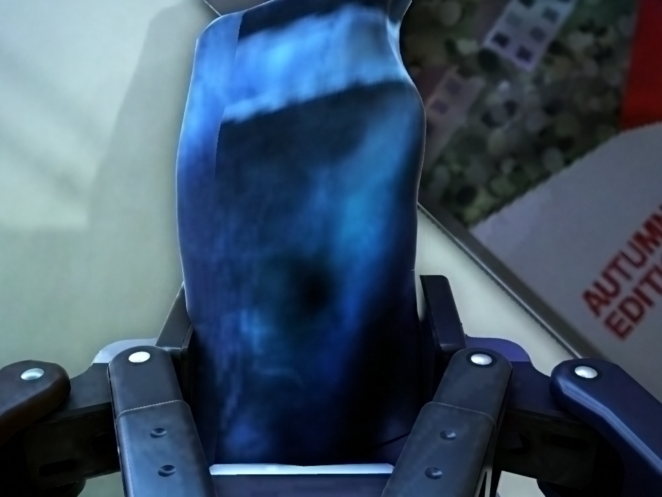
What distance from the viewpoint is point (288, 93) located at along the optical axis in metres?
0.163

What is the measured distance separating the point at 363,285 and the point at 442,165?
0.202ft

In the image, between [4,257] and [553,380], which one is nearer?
[553,380]

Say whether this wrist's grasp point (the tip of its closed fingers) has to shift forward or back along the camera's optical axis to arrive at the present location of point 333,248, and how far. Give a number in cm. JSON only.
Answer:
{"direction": "back", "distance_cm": 3.8}

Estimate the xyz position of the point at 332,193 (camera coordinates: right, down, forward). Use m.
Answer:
(0.000, -0.012, 0.151)

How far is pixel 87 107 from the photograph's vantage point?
201mm

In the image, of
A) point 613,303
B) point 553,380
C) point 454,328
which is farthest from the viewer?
point 613,303

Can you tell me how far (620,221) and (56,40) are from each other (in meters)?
0.168

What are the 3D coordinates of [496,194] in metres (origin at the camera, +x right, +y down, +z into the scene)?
(0.046, -0.015, 0.194)

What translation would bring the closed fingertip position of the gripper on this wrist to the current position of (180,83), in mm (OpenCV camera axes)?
(-39, -62, 18)

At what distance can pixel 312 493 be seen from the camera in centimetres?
10.4

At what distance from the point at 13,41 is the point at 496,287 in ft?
0.507

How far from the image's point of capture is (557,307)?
0.624ft

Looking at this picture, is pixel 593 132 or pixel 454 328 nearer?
pixel 454 328

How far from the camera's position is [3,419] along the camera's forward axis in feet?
0.385

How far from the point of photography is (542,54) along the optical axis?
199 millimetres

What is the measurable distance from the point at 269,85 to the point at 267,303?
56 mm

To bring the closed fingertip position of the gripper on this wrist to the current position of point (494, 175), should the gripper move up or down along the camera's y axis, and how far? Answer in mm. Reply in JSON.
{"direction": "up", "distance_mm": 35}

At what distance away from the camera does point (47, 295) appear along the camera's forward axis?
7.66 inches

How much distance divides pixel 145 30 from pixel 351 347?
11.8 cm

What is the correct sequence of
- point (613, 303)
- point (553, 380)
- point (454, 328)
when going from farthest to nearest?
point (613, 303) > point (454, 328) > point (553, 380)

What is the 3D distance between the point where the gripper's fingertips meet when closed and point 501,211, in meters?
0.058

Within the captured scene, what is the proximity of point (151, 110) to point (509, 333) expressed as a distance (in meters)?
0.118

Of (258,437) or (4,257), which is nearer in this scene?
(258,437)

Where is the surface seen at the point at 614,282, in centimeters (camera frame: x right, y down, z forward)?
(7.7, 0.9, 19.1)

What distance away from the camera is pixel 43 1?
0.205 m

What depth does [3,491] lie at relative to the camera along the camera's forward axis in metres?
0.130
